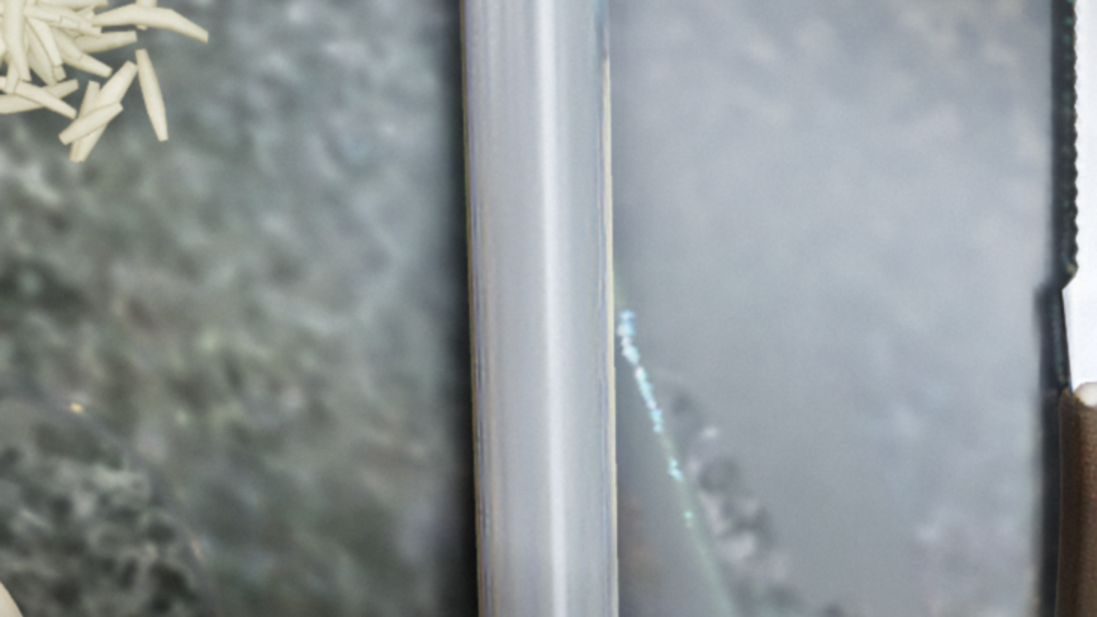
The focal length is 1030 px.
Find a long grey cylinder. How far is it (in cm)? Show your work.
Position in the image: (566, 610)
Endpoints: (471, 360), (613, 355)
Size in the image = sqrt((613 - 471)**2 + (360 - 355)**2) = 142 px
Physical size ~ 2.3 cm
Distance = focal length * physical size / size in the image = 1030 * 2.3 / 142 = 16.7 cm
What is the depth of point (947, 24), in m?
0.18
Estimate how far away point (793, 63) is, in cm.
17.9
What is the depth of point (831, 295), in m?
0.18
